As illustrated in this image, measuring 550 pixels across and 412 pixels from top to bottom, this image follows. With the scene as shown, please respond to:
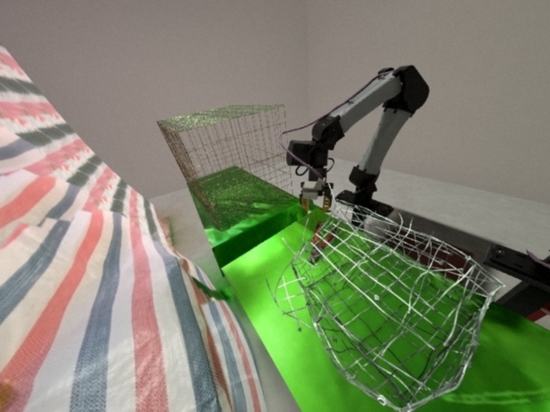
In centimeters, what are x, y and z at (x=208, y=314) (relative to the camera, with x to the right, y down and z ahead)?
(-25.2, 41.2, 65.4)

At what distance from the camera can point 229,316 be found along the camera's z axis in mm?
738

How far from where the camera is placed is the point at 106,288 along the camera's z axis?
0.593 metres

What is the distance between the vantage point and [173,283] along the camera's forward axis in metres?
0.702

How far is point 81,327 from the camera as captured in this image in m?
0.463

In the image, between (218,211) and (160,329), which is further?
(218,211)

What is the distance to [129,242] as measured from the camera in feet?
3.021

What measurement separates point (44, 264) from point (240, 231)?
549 millimetres

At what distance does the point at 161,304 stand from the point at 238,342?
0.310 metres

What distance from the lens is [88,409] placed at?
0.345 meters

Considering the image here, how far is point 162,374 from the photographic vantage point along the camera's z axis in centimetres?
43.6

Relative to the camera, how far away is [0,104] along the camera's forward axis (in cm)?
73.9

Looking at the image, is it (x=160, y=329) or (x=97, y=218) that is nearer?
(x=160, y=329)

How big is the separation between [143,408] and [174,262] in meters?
0.519

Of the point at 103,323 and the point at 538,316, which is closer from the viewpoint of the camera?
the point at 103,323

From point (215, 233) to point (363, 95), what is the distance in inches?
25.68

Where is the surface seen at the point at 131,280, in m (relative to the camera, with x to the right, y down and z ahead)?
(-0.546, 0.282, 0.655)

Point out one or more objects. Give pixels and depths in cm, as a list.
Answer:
- silver wire mesh (475,343): 22.0 cm
